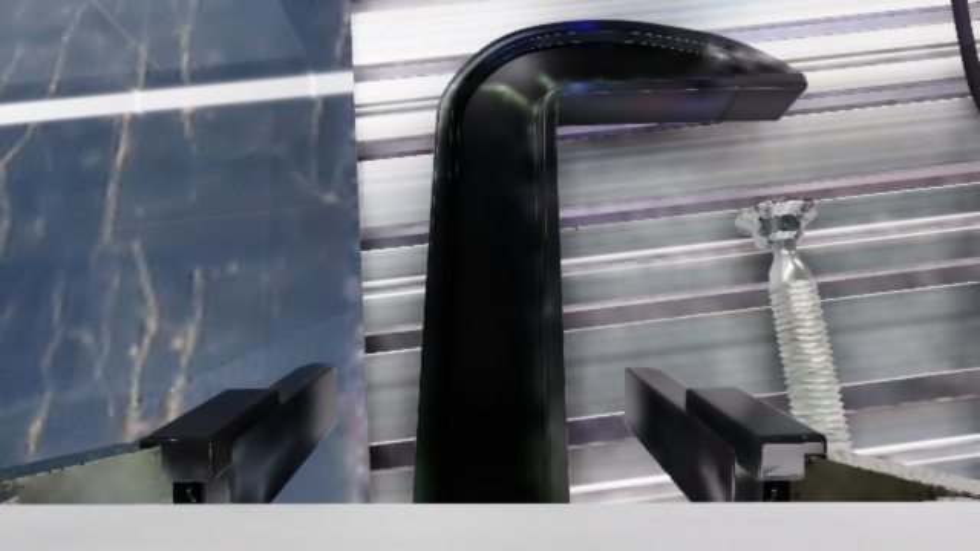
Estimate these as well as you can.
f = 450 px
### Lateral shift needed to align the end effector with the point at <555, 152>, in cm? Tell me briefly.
2.7 cm right, approximately.

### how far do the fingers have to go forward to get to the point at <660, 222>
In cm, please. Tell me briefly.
That'd be 5.4 cm.

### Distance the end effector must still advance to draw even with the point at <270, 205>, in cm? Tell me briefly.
The point at <270, 205>: 5.5 cm.

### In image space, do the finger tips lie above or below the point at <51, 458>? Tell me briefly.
The finger tips appear above the point at <51, 458> in the photo.

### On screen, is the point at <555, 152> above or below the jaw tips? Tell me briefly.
In the image, the point at <555, 152> is above the jaw tips.

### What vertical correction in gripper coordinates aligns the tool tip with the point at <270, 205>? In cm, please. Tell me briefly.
Move 6.0 cm up.

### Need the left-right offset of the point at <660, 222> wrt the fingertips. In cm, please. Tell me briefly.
Roughly 7.0 cm right for the point at <660, 222>.

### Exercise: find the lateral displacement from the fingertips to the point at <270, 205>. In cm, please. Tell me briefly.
8.3 cm left, roughly.

